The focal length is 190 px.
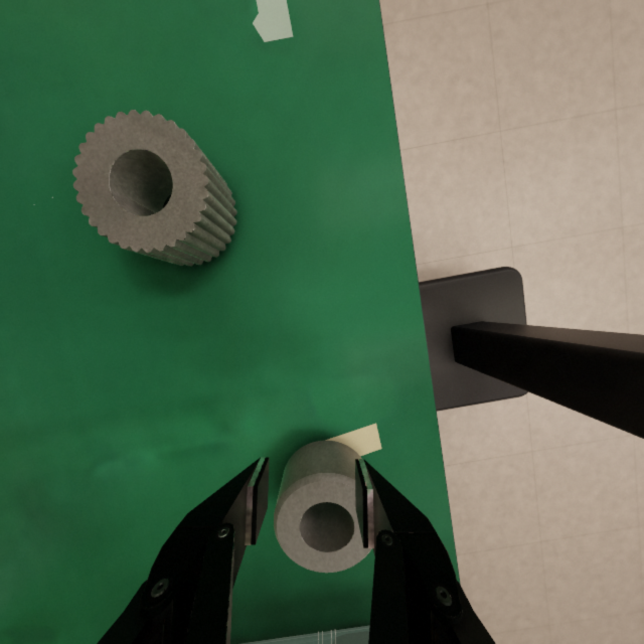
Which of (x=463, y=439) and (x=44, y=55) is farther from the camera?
(x=463, y=439)

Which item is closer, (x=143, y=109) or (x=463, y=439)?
(x=143, y=109)

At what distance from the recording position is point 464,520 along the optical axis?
1.148 metres

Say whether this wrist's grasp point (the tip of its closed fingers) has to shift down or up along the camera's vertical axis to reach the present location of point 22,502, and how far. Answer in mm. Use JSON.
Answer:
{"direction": "down", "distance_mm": 123}

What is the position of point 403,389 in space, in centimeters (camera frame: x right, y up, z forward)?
(9.2, -7.8, 21.4)

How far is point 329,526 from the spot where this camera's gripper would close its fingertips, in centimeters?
14.5

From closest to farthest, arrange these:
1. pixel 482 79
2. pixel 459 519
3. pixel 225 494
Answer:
1. pixel 225 494
2. pixel 482 79
3. pixel 459 519

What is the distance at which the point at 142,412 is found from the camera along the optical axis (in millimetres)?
216

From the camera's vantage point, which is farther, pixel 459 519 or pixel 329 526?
pixel 459 519

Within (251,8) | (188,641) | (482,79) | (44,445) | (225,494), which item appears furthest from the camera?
(482,79)

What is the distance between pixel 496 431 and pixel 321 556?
1.452 m

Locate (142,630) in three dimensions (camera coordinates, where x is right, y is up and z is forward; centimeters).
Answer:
(-4.1, -7.0, 4.3)

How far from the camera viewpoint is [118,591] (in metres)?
0.233

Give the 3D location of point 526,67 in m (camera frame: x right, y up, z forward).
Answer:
(1.044, 1.296, 0.954)

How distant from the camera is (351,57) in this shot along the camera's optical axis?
187 millimetres

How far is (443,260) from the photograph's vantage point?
1.028 meters

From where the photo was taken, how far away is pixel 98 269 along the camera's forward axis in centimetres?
20.3

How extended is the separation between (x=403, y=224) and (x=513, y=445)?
162.2 cm

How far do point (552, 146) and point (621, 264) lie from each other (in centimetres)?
74.5

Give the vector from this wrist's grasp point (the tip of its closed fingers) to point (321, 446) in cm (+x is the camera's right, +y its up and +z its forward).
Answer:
(0.5, -4.3, 9.4)

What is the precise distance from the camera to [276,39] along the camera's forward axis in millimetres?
186

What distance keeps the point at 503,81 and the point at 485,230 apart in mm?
744

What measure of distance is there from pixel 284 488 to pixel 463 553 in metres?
1.863

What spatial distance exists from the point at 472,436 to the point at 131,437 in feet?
4.992

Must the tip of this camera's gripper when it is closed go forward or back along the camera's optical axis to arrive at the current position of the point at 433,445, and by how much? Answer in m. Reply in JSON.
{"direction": "forward", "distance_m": 0.109}

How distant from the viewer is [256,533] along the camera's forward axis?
8.7 centimetres

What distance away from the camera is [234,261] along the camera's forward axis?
0.203m
